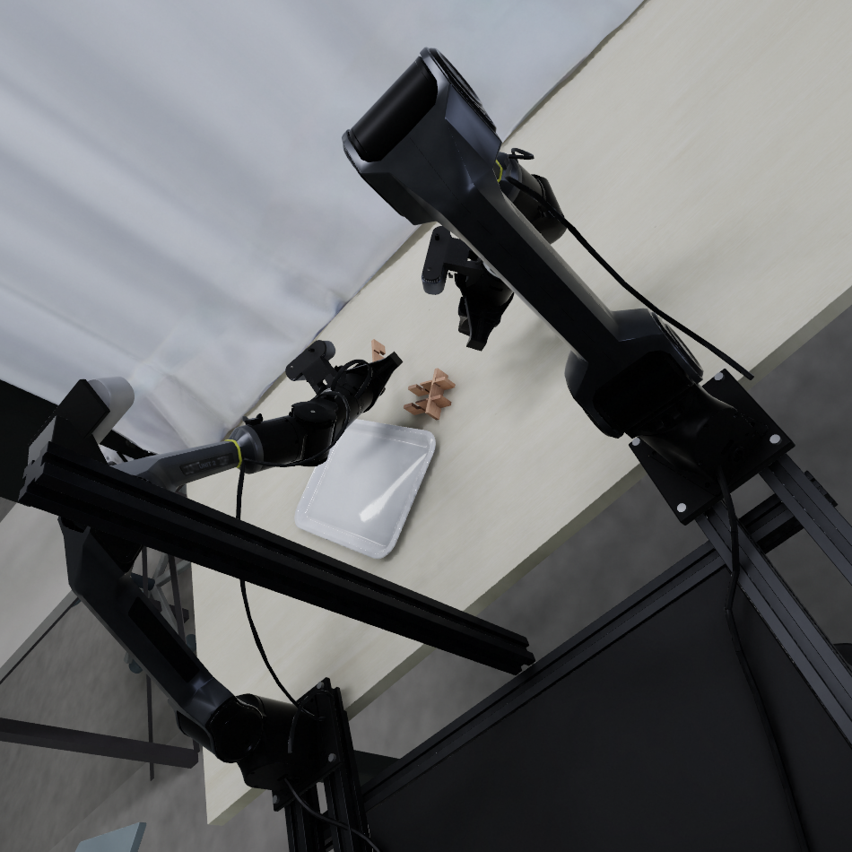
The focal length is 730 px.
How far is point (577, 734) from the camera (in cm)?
70.3
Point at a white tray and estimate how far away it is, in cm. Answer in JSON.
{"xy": [363, 496], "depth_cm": 108.6}
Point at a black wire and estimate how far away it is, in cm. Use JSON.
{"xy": [778, 755], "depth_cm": 57.4}
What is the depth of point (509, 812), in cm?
71.5
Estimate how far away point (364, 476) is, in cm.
110.5
